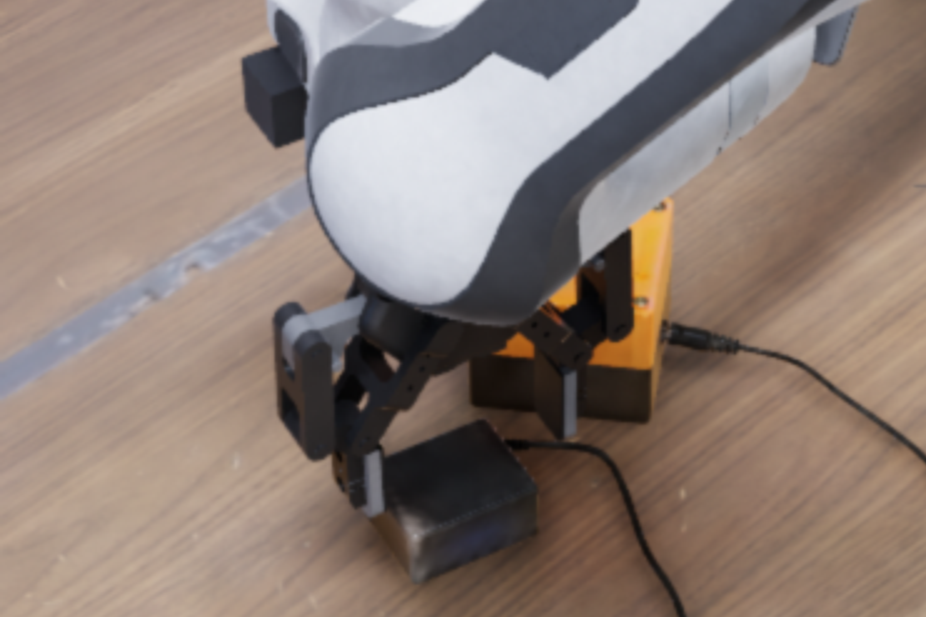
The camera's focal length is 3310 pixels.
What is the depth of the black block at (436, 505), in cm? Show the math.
Actual size ~ 6.4 cm
Edge pixels: (377, 529), (526, 471)
Size in the image = sqrt((526 - 377)**2 + (529 - 471)**2) = 160 px
Distance = focal length * actual size / size in the image = 3310 * 6.4 / 160 = 132.4 cm
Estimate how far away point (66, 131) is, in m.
1.495
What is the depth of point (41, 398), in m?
1.372
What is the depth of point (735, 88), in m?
1.029
